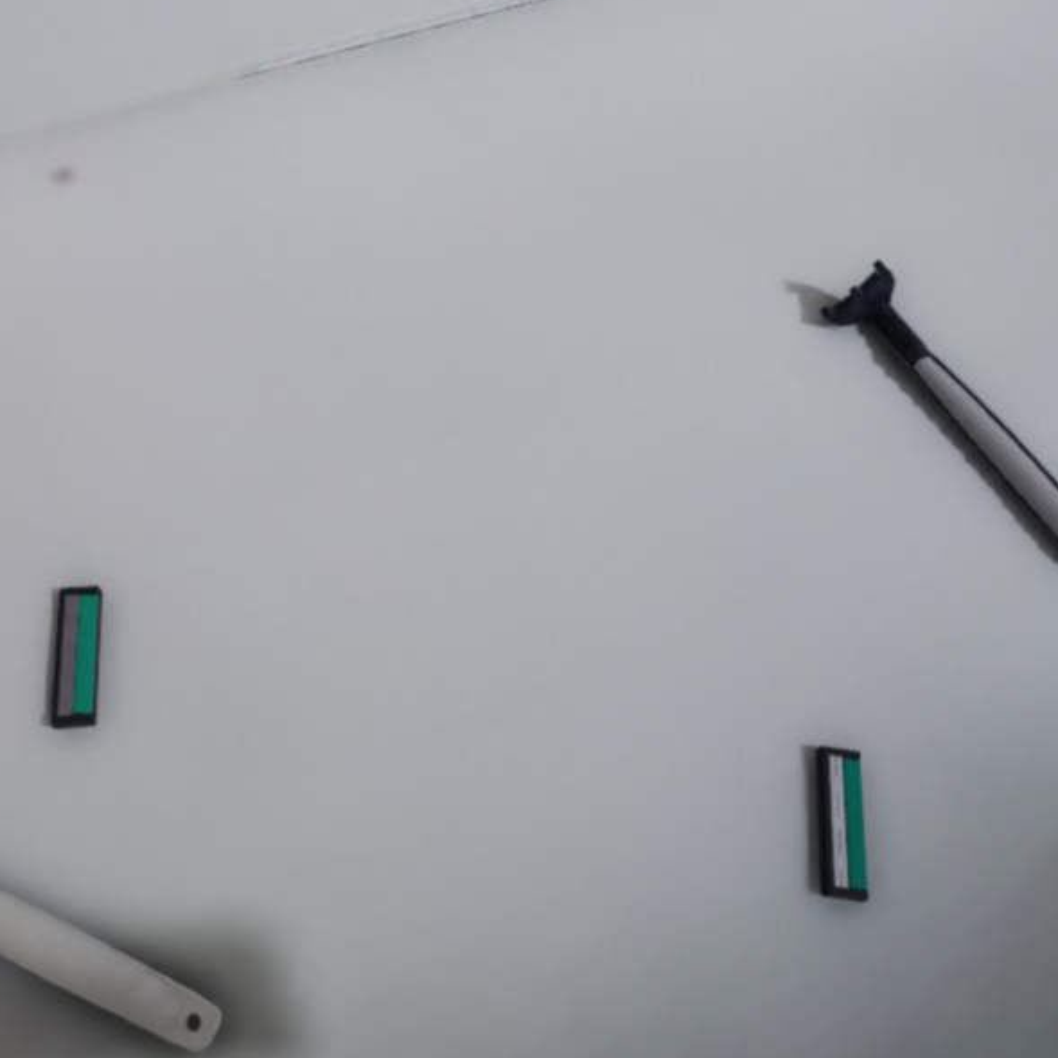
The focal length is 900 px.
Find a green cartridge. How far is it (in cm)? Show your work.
Position in the image: (839, 855)
Endpoints: (838, 749), (844, 899)
Span in the image = sqrt((844 - 838)**2 + (899 - 749)**2) = 150 px
Real span ~ 3.8 cm
Distance from the camera = focal length * real span / span in the image = 900 * 3.8 / 150 = 22.8 cm
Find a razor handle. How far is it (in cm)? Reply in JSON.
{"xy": [1042, 491], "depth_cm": 27.3}
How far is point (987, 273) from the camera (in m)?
0.32
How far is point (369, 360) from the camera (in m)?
0.29
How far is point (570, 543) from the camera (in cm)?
26.6
